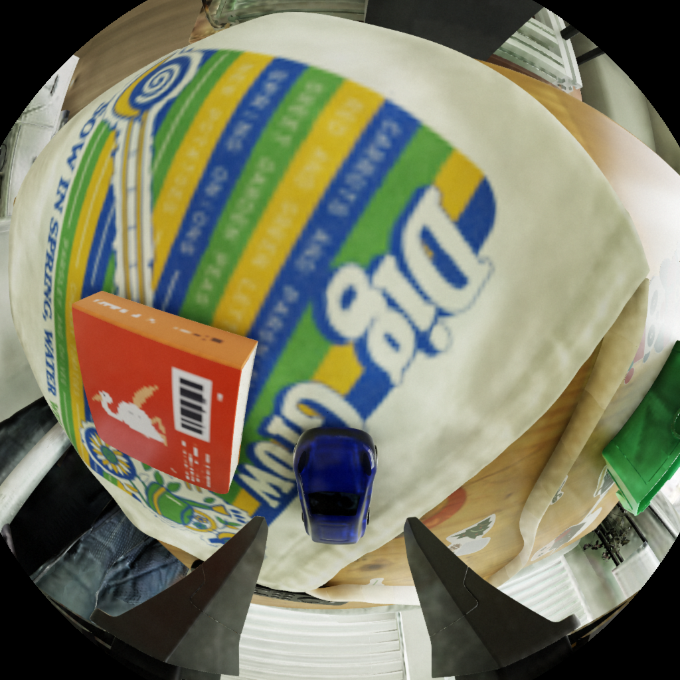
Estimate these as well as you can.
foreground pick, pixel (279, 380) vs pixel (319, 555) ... pixel (279, 380)
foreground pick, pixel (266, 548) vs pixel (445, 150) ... pixel (445, 150)
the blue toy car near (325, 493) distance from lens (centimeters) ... 9.4
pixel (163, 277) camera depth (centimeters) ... 8.0
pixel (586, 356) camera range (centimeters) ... 7.9
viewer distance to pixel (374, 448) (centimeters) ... 9.7
